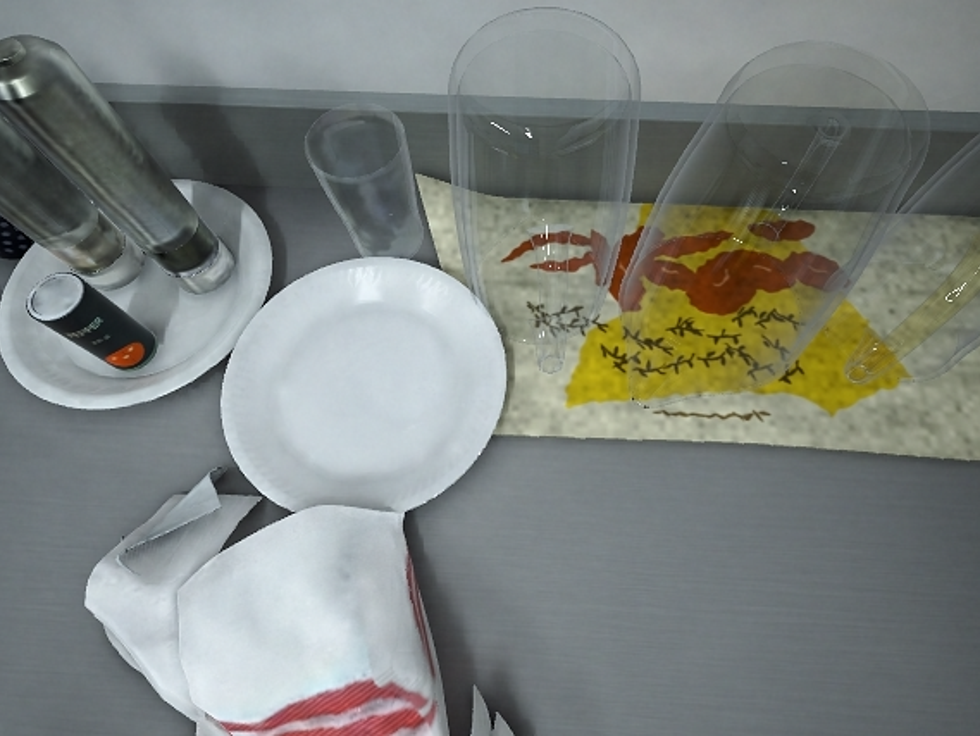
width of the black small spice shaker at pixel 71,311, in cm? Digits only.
4.2
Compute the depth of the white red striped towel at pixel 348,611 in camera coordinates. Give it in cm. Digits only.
35.9
